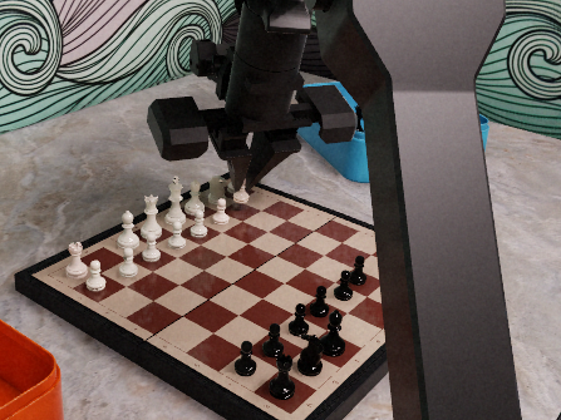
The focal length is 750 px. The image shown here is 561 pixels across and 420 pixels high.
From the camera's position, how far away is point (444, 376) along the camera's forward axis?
0.927ft

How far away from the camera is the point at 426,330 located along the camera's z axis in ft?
0.936

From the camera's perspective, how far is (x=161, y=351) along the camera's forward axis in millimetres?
544

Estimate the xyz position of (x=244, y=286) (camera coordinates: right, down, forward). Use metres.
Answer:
(-0.031, 0.064, 0.629)

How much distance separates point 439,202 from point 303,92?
16.74 inches

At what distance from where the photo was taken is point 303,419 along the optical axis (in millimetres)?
498

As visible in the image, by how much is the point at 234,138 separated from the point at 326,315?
6.83 inches

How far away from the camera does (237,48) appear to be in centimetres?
61.9

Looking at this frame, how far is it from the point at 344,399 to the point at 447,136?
266mm

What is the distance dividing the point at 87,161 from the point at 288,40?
36.8 cm

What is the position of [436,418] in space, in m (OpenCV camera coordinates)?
(0.056, 0.075, 0.278)

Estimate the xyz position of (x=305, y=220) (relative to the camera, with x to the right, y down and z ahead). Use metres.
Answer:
(0.024, 0.010, 0.743)

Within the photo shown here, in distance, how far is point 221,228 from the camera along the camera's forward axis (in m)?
0.715

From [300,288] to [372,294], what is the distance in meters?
0.060

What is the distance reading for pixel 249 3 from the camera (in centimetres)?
58.9

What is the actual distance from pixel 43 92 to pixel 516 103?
69.0cm

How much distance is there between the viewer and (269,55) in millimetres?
603

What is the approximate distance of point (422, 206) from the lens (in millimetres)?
296
